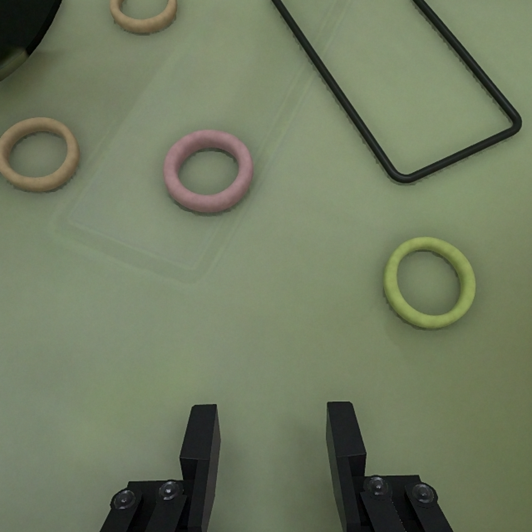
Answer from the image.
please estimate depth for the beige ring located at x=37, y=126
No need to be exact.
approx. 22 cm

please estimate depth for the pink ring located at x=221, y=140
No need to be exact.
approx. 22 cm

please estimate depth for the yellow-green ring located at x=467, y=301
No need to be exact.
approx. 19 cm

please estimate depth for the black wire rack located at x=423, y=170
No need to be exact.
approx. 21 cm

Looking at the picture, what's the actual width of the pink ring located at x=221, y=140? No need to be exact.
approx. 4 cm

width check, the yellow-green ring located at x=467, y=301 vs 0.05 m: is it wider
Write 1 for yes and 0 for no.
0

